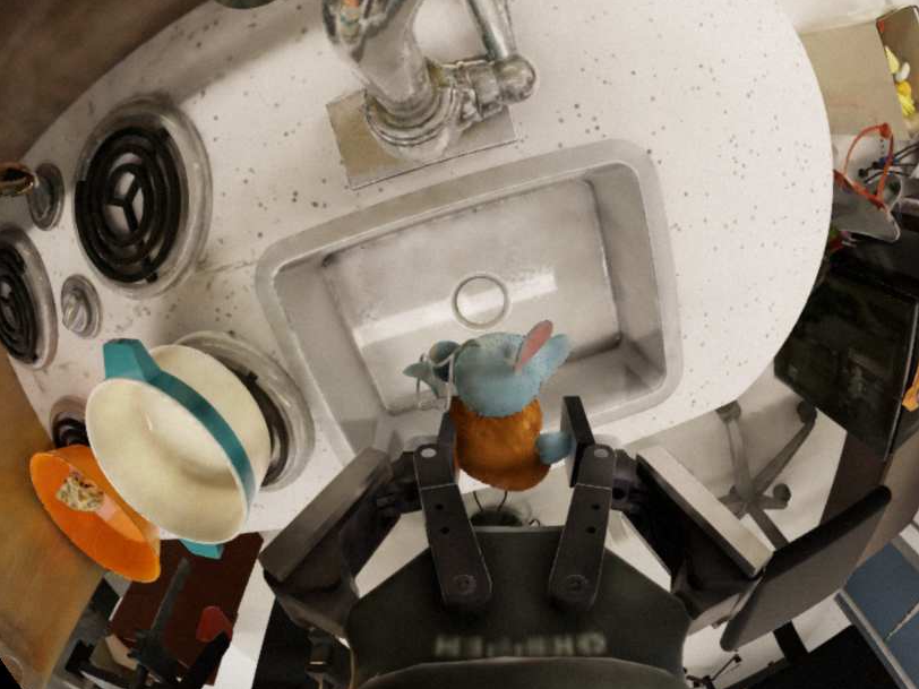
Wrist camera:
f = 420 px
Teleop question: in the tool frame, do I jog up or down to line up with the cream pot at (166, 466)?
Down.
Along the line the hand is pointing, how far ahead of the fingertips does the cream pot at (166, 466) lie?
0.8 inches.
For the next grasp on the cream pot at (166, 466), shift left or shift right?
Left.
